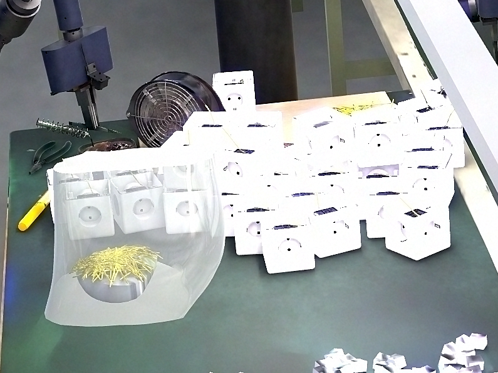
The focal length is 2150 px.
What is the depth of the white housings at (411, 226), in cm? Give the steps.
Real size: about 10.4 cm
Edges: (384, 228), (449, 224)
Size in pixels = sqrt((449 - 384)^2 + (228 - 224)^2) = 65 px
Distance = focal length * real size / size in pixels = 2150 * 10.4 / 65 = 344.0 cm
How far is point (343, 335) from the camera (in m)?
3.180
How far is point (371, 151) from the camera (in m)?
3.590
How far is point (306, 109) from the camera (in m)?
4.109
